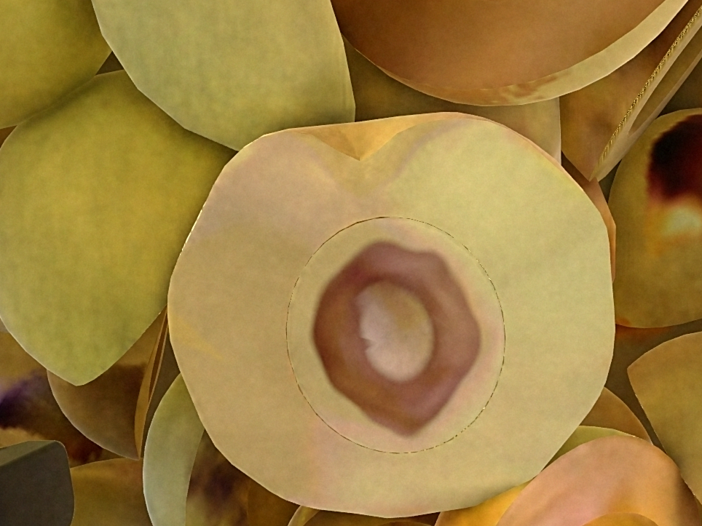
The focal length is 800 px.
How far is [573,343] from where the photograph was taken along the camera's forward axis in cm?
11.7

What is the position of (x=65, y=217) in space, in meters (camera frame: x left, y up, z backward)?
(0.045, 0.007, -0.130)

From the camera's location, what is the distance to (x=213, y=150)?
0.136 meters

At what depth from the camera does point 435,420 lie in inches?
4.81

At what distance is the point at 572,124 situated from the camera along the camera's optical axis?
0.516 ft

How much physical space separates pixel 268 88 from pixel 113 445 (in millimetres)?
109

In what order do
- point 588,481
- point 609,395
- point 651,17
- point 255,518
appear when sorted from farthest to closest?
point 609,395 → point 255,518 → point 588,481 → point 651,17

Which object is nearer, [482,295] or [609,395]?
[482,295]

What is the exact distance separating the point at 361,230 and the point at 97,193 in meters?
0.046

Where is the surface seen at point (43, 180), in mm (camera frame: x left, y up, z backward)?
(50, 13, -132)

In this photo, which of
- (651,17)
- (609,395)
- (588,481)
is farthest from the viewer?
(609,395)

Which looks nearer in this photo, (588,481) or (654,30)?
(654,30)

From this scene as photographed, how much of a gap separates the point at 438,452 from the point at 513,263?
34mm

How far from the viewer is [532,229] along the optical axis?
110 mm

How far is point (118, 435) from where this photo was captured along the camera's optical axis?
0.603 ft

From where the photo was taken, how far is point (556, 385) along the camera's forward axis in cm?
12.0

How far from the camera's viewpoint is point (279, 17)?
0.107 metres

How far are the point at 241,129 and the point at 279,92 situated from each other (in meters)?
0.011

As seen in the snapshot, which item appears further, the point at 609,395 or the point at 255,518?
the point at 609,395

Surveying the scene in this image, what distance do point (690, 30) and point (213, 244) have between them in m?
0.097

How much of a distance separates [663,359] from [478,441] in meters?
0.066

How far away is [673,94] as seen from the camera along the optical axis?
0.201 m

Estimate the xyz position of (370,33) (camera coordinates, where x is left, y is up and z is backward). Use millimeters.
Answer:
(-3, 35, -124)
